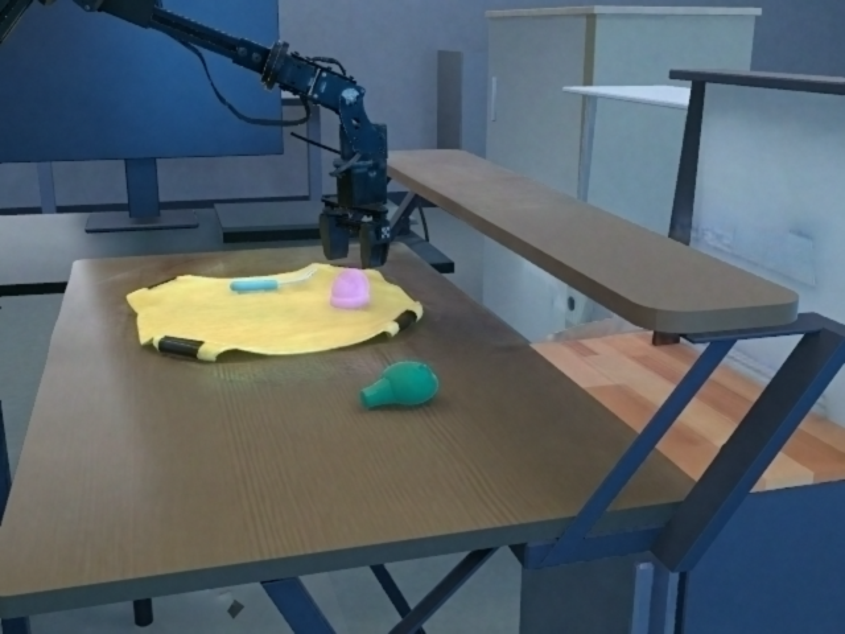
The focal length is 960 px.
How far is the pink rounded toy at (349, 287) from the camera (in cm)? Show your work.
Real size ≈ 4.2 cm
Endpoints: (349, 269), (349, 308)
Size in pixels = 308 - 269 = 39 px
Distance from the camera = focal length * real size / size in pixels = 960 * 4.2 / 39 = 103.4 cm
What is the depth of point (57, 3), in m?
1.749
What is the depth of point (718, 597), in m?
0.939
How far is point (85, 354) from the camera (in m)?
0.883
